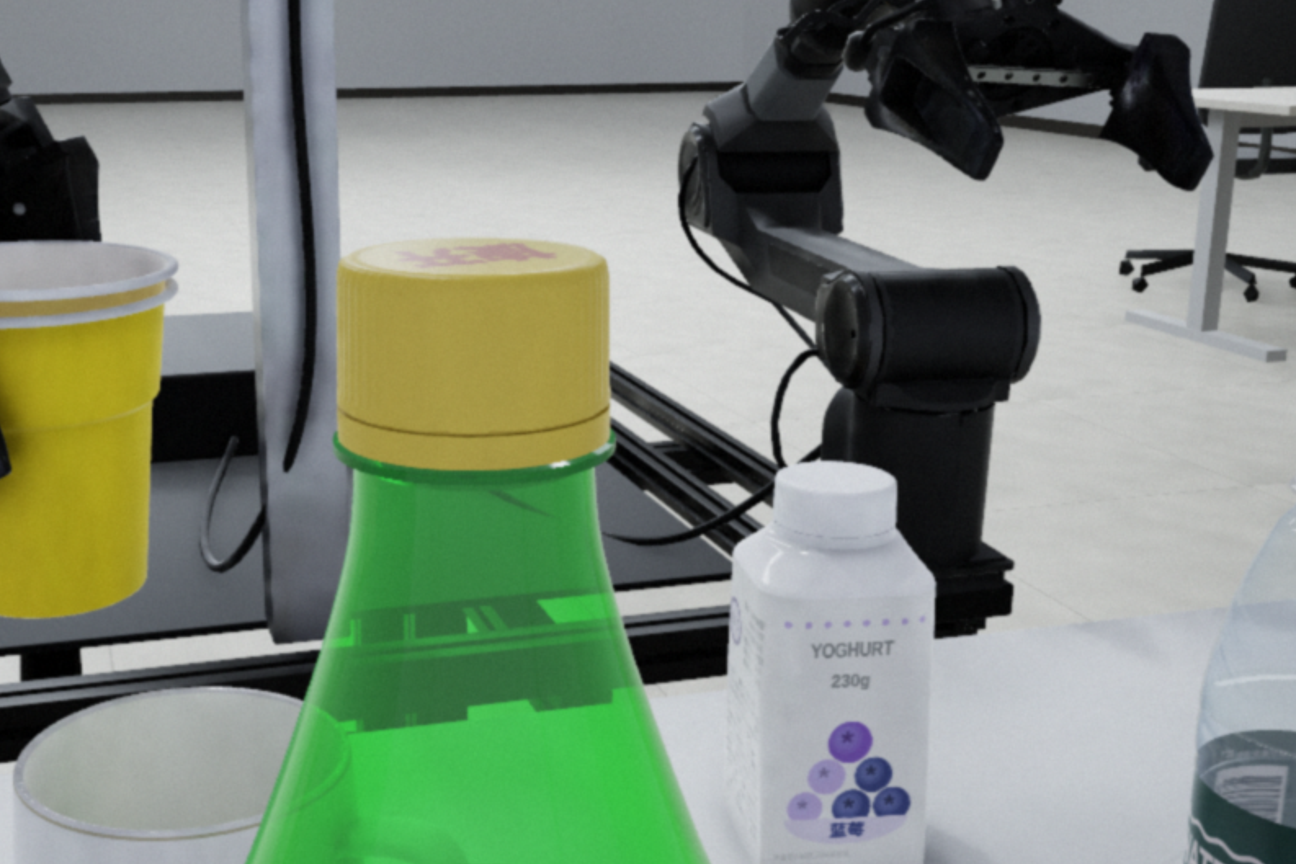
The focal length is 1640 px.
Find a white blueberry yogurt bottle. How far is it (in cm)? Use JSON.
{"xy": [822, 752], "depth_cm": 50.9}
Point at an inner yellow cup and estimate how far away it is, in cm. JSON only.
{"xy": [41, 268], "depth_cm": 45.4}
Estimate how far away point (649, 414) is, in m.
1.32
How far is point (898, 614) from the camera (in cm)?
49.9
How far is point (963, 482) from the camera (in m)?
0.84
